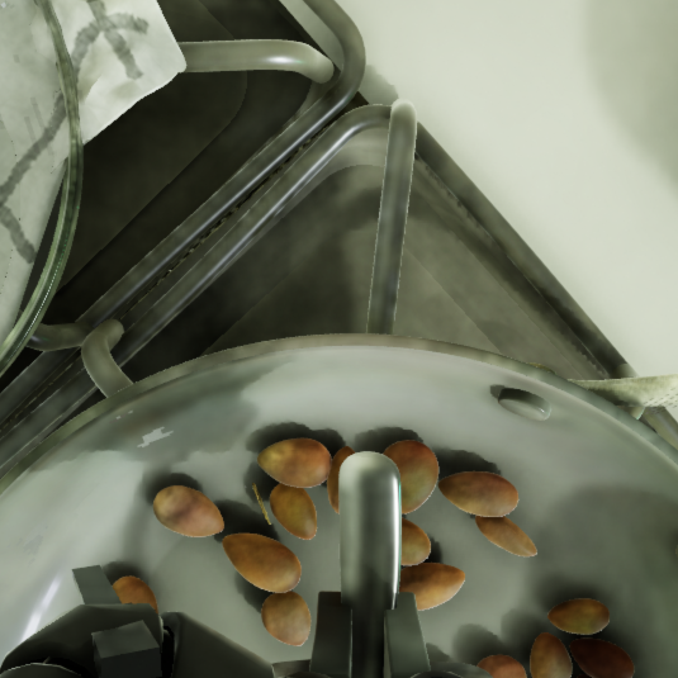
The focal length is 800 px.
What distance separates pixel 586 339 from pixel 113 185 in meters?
0.156

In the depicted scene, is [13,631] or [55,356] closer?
[13,631]

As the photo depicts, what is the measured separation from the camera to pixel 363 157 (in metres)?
0.243

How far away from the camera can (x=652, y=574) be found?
0.647 feet

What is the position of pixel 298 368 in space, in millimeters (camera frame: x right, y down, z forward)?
(-9, 7, 180)

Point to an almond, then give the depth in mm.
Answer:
(563,615), 202 mm

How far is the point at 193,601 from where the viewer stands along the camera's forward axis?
0.693 feet

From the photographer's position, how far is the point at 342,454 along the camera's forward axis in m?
0.197

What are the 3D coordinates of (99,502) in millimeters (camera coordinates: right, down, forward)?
(-59, 40, 198)

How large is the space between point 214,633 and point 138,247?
18.1cm

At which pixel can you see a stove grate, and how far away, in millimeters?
[403,118], 202 millimeters

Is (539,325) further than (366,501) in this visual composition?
Yes

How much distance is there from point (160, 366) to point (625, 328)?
14.7 centimetres

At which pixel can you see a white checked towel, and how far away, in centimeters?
(114, 46), 18.5 centimeters

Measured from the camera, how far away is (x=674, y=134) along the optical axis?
23.4 centimetres

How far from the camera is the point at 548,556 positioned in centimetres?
20.7

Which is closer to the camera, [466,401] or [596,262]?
[466,401]

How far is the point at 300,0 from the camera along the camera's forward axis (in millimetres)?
232

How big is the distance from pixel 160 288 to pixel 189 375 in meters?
0.085

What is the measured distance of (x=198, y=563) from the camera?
0.210 metres
